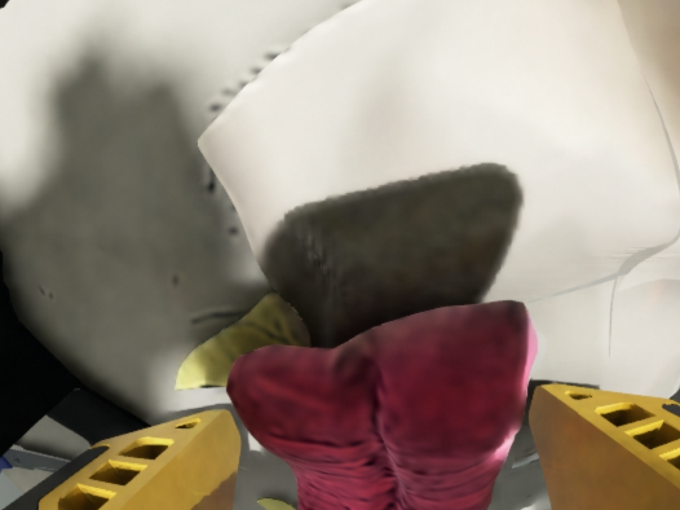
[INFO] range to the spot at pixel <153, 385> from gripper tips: 70 millimeters
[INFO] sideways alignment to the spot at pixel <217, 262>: Left 38 millimeters
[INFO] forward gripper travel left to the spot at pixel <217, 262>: 6 millimeters
